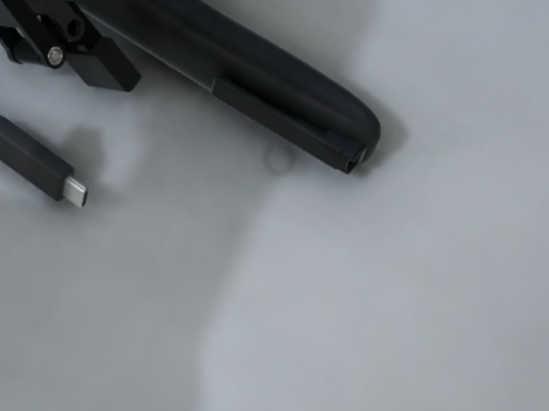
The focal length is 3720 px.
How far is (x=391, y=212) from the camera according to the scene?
1078 millimetres

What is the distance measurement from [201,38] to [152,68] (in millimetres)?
28

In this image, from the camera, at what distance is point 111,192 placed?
1.07 m

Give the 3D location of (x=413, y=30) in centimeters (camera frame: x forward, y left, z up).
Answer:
(110.2, -4.1, 5.2)

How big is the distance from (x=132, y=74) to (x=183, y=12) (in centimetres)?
2.3

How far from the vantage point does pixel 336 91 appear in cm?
106.7

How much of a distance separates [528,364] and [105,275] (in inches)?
4.86

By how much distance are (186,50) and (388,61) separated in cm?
6.4

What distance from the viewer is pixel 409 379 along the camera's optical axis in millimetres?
1057

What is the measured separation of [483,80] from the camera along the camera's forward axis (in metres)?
1.10

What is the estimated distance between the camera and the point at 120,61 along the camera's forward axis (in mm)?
1070

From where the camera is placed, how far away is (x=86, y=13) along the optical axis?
43.24 inches

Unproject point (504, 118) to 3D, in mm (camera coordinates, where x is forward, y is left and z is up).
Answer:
(1092, -67, 26)

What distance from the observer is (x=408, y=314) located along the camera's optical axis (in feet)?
3.49
